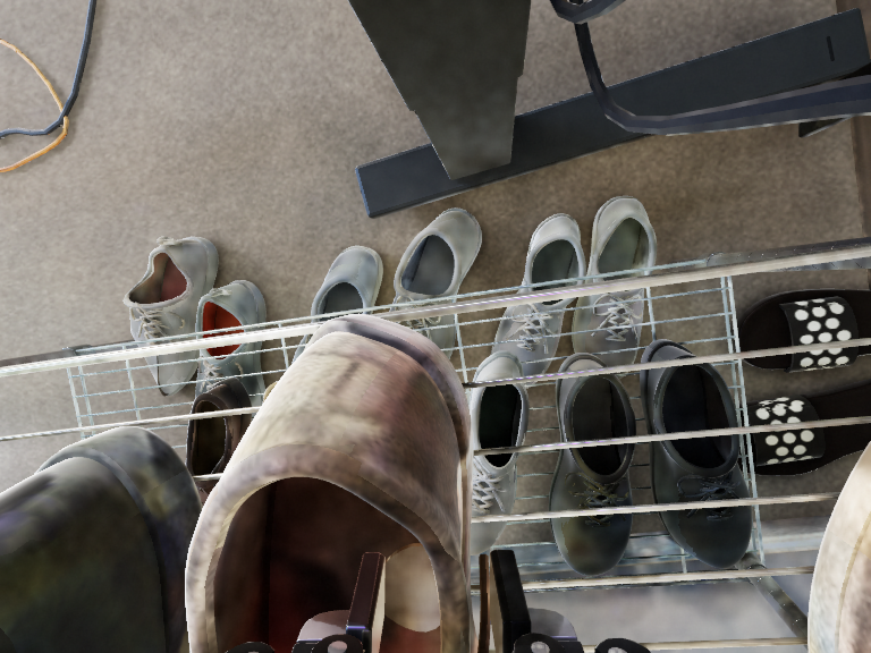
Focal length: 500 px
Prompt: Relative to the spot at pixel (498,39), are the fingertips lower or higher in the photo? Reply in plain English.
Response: The fingertips are lower in the photo.

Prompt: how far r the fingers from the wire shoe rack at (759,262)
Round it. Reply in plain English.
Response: I'd put it at 0.17 m.

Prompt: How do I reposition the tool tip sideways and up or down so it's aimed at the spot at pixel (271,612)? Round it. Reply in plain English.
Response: Just 0.07 m to the left and 0.04 m down.

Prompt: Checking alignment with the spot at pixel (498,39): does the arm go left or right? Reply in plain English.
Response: For the spot at pixel (498,39), it's right.

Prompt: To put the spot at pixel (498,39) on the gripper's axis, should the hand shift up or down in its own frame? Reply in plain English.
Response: In the tool frame, pointing straight at the spot at pixel (498,39) requires the gripper to move up.

